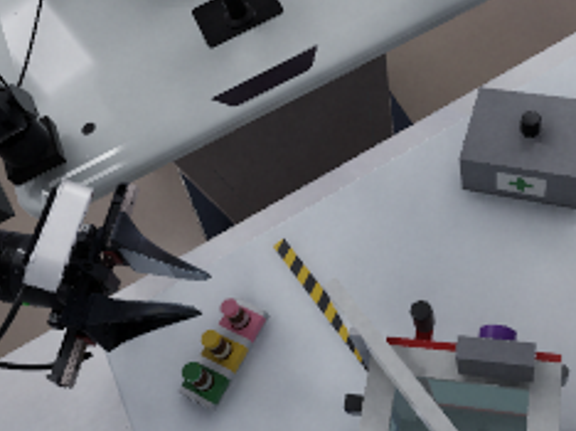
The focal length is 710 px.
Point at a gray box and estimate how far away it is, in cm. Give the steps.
Position in the image: (550, 141)
Edge pixels: (519, 196), (536, 94)
Span in the image = √((536 - 519)² + (196 - 94)²) = 103 px
Actual span ≈ 9.7 cm
Distance = focal length × actual span / span in the image = 710 × 9.7 / 103 = 66.9 cm
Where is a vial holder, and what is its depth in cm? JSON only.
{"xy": [235, 336], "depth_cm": 65.2}
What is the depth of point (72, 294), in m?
0.53
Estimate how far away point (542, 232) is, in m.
0.65
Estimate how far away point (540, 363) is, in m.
0.42
